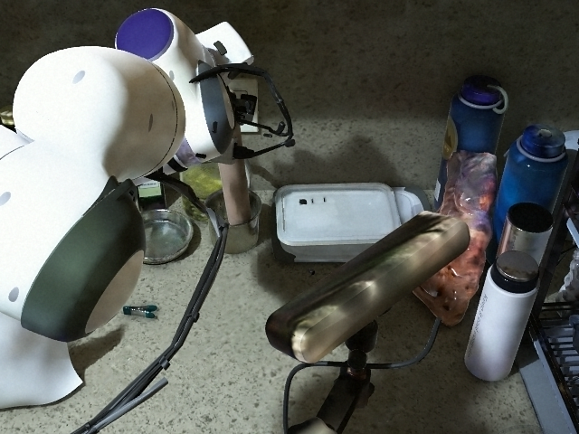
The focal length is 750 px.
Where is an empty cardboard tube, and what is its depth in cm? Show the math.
Location: (233, 203)
Edge pixels: (223, 194), (247, 190)
Apparent span = sqrt((247 - 223)**2 + (194 - 190)**2) = 24 px
True span ~ 4.1 cm
Depth = focal length * true span / apparent span = 750 * 4.1 / 24 = 128.1 cm
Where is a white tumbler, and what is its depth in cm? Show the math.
Location: (519, 268)
Edge pixels: (477, 307), (526, 323)
Apparent span = sqrt((526 - 477)**2 + (323 - 307)**2) = 52 px
True span ~ 7.1 cm
Depth = focal length * true span / apparent span = 750 * 7.1 / 52 = 102.4 cm
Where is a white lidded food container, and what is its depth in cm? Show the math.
Location: (297, 225)
Edge pixels: (276, 215), (397, 212)
Apparent span = sqrt((397 - 276)**2 + (215 - 212)**2) = 121 px
True span ~ 23.1 cm
Depth = focal length * true span / apparent span = 750 * 23.1 / 121 = 143.2 cm
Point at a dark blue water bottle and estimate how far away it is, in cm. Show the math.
Location: (469, 104)
Edge pixels: (444, 138), (495, 151)
Apparent span = sqrt((495 - 444)**2 + (151 - 138)**2) = 53 px
True span ~ 9.3 cm
Depth = focal length * true span / apparent span = 750 * 9.3 / 53 = 131.6 cm
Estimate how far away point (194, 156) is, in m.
0.860
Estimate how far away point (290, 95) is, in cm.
134.7
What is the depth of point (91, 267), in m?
0.467
